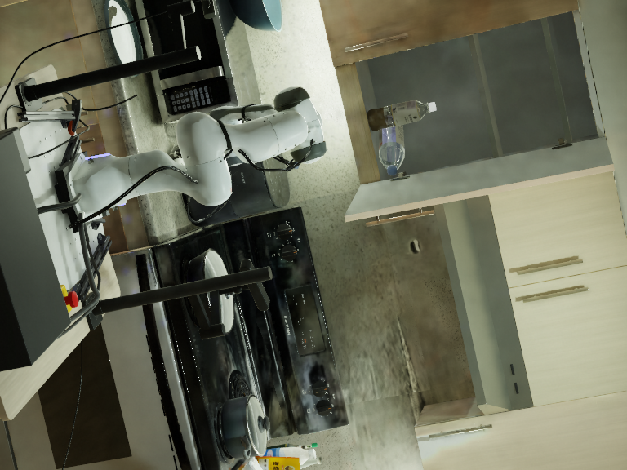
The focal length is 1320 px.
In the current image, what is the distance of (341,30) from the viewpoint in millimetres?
4136

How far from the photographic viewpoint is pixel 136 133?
4.008m

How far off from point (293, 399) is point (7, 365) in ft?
5.533

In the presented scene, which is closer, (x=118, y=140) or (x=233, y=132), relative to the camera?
(x=233, y=132)

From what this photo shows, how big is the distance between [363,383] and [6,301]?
1.921m

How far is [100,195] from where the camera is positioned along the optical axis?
3461 mm

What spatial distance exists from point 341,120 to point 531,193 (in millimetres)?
747

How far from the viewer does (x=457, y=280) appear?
157.65 inches

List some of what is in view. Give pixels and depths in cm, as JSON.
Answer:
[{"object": "bottle", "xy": [418, 112], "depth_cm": 414.2}, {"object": "open cupboard door", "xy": [552, 170], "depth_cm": 375.6}, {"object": "saucepan", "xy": [236, 432], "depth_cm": 400.7}]

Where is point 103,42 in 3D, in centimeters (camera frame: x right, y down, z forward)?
(-63.0, -57.9, 396.3)

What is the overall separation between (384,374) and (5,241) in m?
1.940

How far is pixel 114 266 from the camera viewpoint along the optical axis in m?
3.937

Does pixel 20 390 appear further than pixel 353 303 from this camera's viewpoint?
No

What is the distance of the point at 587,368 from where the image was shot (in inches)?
161.56

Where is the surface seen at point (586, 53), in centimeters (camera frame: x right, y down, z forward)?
(83.0, -55.2, 401.8)

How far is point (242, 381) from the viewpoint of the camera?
14.213ft

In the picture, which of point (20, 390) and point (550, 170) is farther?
point (550, 170)

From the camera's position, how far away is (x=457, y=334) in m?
4.477
